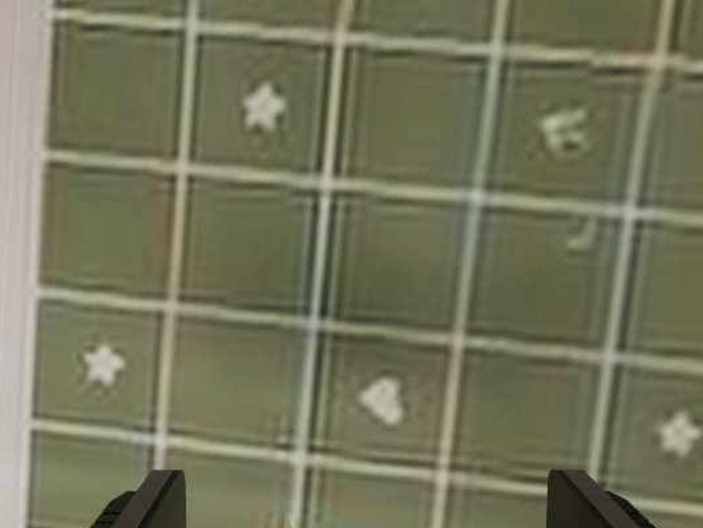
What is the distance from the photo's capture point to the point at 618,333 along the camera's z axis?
21.5 centimetres

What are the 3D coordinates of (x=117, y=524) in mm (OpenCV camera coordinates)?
(-44, 49, 118)

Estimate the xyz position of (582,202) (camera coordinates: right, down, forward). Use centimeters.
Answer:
(7.5, -2.0, 21.3)

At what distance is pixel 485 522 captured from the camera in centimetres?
22.3

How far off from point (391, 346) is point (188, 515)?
0.315 feet

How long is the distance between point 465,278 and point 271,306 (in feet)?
0.22

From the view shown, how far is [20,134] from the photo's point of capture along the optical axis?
0.724 ft

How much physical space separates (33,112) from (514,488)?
210 mm

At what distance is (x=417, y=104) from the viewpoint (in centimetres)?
21.3

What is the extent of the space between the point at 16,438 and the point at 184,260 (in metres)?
0.09

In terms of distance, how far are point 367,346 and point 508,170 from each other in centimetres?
7.5

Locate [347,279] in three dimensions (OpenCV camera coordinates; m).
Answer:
(-0.001, 0.005, 0.219)

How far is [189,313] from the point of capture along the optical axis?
222mm

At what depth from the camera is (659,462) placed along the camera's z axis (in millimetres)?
218

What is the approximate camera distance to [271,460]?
0.23 meters

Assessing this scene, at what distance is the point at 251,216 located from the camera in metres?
0.22

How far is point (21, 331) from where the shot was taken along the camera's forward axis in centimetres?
22.6

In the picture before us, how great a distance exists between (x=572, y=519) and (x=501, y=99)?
0.431 ft
